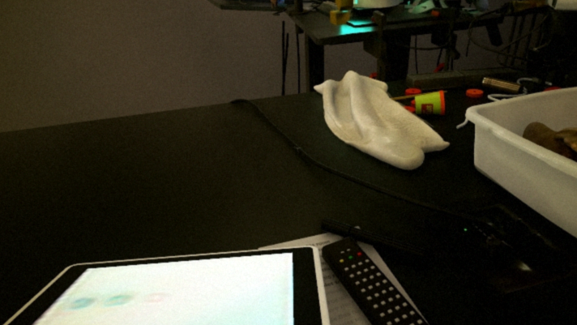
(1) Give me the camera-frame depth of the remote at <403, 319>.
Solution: 38.8 centimeters.
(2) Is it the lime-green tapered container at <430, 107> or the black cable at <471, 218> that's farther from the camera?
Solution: The lime-green tapered container.
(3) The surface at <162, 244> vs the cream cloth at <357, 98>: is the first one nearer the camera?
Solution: Yes.
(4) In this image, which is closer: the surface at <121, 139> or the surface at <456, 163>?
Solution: The surface at <456, 163>.
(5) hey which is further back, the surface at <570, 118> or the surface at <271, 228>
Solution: The surface at <570, 118>.
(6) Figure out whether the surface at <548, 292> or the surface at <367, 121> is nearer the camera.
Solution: The surface at <548, 292>.
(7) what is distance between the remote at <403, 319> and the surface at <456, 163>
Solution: 36.8 centimeters.
